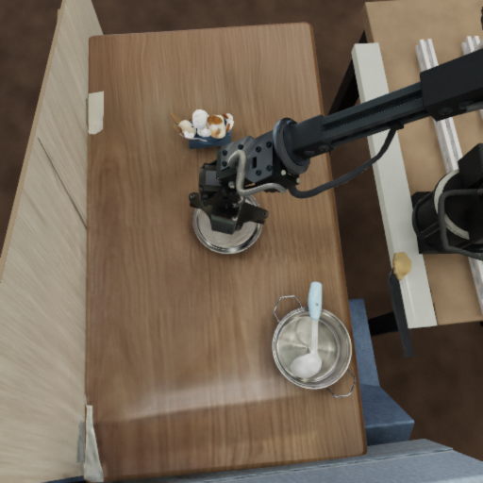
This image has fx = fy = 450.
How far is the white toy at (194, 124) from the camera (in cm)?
64.2
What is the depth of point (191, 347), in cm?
59.6
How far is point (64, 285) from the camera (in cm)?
52.5
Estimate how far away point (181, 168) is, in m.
0.664
